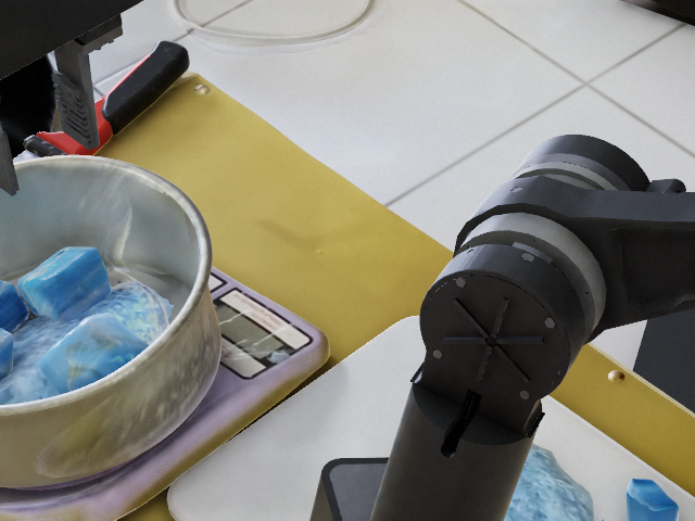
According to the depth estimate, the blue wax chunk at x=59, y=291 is 1.20m from the camera.
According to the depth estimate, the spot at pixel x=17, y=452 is 1.12m from the camera.
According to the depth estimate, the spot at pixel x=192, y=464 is 1.19m from the camera.
